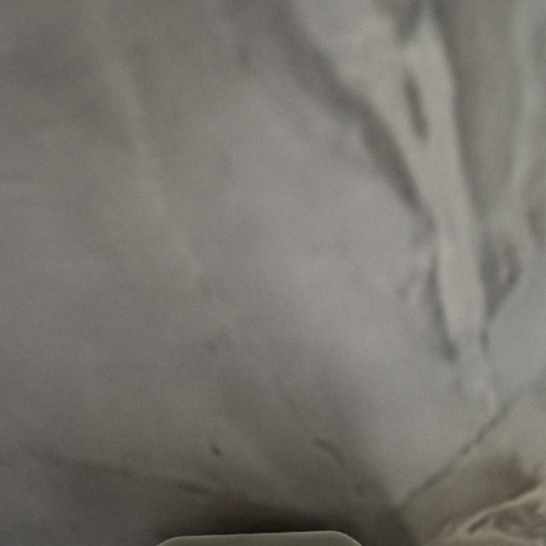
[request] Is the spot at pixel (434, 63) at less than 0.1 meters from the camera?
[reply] Yes
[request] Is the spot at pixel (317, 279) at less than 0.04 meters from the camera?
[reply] No
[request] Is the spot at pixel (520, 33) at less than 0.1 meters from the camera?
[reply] Yes
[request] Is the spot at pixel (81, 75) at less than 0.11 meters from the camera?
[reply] Yes
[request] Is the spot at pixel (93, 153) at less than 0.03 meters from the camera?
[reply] No
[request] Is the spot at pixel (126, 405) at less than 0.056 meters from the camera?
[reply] No
